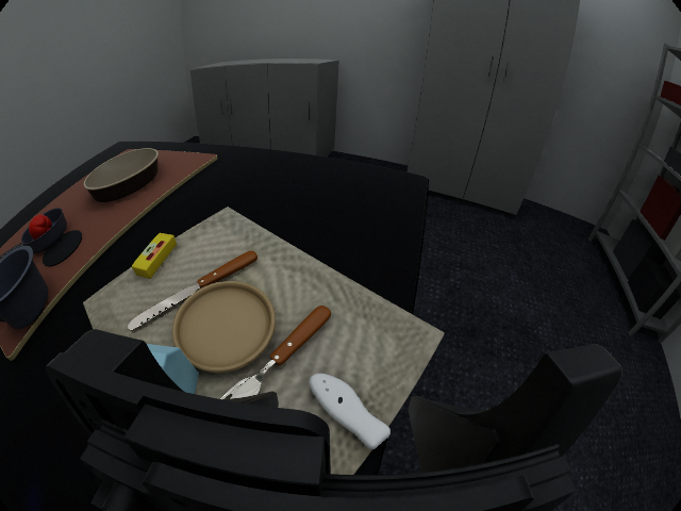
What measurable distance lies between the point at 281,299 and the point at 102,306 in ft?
0.883

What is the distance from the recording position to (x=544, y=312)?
4.155 feet

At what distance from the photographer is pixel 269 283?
0.366m

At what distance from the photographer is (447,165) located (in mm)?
1842

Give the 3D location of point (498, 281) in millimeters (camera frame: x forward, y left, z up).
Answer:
(1425, -872, -144)

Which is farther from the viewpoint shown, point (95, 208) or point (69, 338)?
point (95, 208)

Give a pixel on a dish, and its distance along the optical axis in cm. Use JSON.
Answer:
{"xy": [121, 176], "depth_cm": 54.1}

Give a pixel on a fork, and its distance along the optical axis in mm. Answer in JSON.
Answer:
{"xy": [284, 351], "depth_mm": 285}

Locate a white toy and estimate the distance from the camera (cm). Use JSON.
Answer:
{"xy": [329, 394], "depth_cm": 24.8}

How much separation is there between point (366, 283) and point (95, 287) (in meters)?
0.419

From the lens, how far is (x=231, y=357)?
27.9cm

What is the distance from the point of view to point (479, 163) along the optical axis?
1.747 metres

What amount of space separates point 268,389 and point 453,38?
1900mm

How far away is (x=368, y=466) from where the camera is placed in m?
0.212

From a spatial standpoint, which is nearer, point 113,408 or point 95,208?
point 113,408

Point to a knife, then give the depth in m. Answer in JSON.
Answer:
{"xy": [229, 269], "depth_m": 0.366}

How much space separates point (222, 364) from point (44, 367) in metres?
0.287

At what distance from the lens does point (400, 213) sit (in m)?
0.509

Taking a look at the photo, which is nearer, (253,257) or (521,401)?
(521,401)

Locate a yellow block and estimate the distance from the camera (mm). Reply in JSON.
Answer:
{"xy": [144, 261], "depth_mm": 351}

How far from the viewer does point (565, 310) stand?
50.21 inches

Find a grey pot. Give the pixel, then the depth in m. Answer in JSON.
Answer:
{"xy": [19, 312], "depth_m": 0.223}

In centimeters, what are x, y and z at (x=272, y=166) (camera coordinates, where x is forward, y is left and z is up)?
(62.5, 15.4, 20.3)
